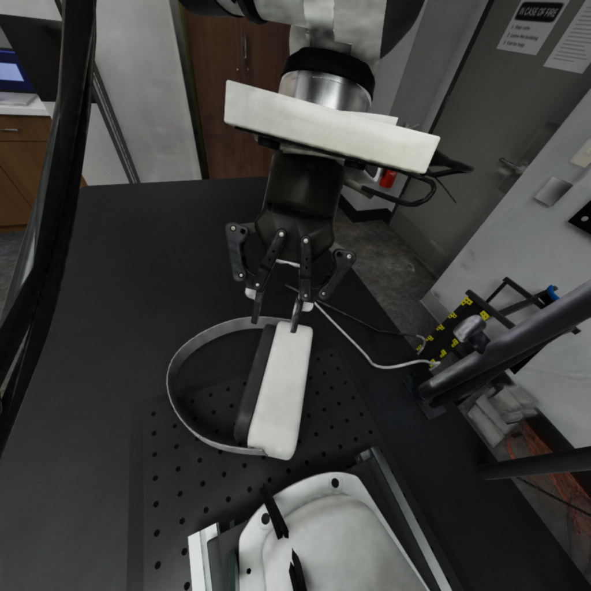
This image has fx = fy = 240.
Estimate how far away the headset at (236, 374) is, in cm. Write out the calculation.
Physical size ≈ 18.9 cm
Endpoints: (226, 450), (245, 317)
Size in pixels = sqrt((245 - 226)^2 + (450 - 317)^2) = 134 px
Depth = focal length * physical size / size in pixels = 240 * 18.9 / 134 = 33.9 cm
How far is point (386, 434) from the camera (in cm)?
36.1
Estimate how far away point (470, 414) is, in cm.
142.2
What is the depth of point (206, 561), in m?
0.240
